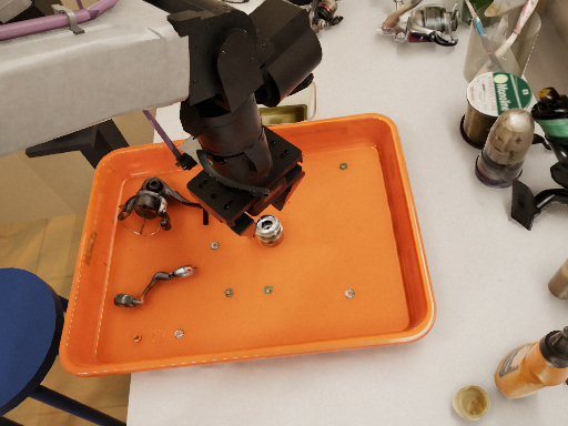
I wonder if the orange bottle at (521, 367) is further away from the camera than the fishing reel at (407, 27).
=> No
I wonder if the spot at pixel (62, 107) is further away from the camera than the spot at pixel (195, 92).
=> No
I wonder if the spot at pixel (279, 382) is further away from the camera than the spot at pixel (361, 105).
=> No
I wonder if the spot at pixel (543, 277) is further away from the camera than the spot at pixel (428, 168).
=> No
I want to know how far the spot at pixel (493, 211) is from the camera.
=> Roughly 0.59 m
